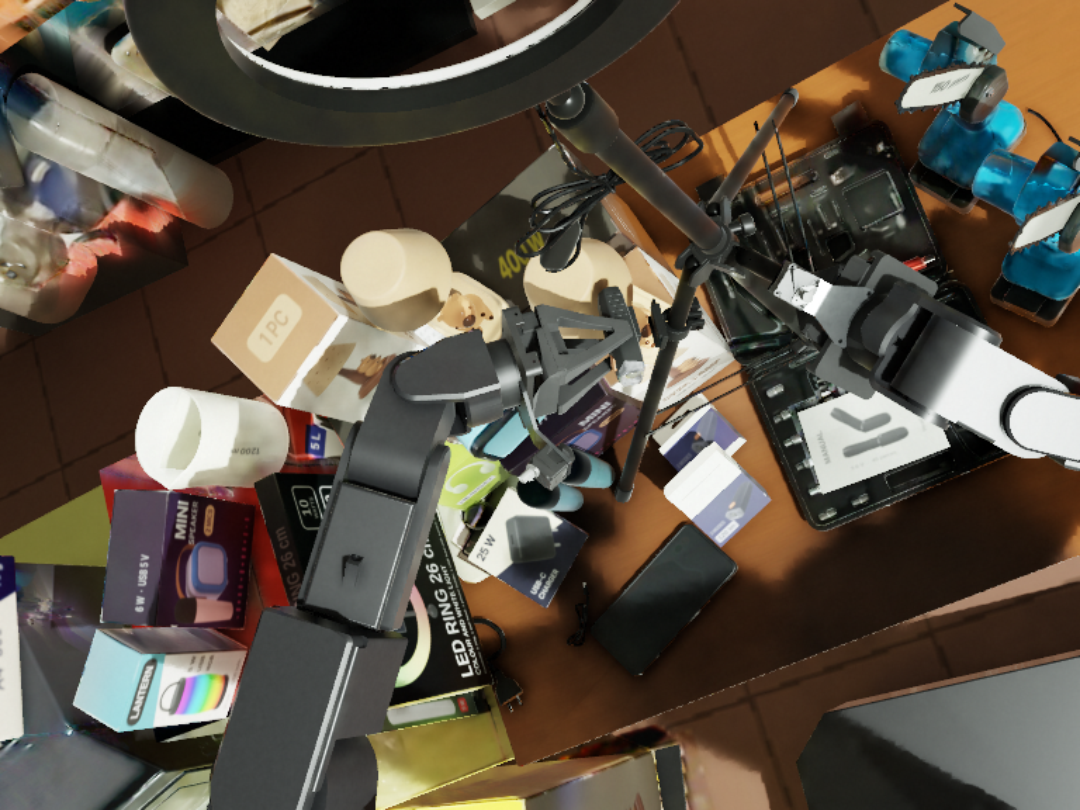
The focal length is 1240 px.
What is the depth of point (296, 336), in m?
1.113
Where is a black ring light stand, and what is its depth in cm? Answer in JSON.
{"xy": [402, 101], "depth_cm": 61.9}
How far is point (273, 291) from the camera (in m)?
1.130
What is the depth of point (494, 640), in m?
1.435
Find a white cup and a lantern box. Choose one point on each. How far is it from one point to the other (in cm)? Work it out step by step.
White cup: at (213, 433), depth ≈ 123.1 cm
Lantern box: at (169, 674), depth ≈ 123.8 cm
Difference in the image plane ≈ 24.5 cm
Depth difference = 123.8 - 123.1 = 0.7 cm
Distance = sqrt(difference in the image plane^2 + depth difference^2) = sqrt(24.5^2 + 0.7^2) = 24.5 cm
